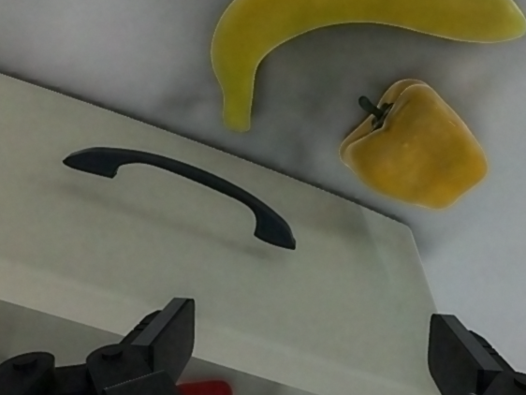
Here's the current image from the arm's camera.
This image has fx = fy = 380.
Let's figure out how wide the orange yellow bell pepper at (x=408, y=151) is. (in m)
Approximately 0.093 m
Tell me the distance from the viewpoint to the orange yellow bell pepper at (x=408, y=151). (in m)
Approximately 0.221 m
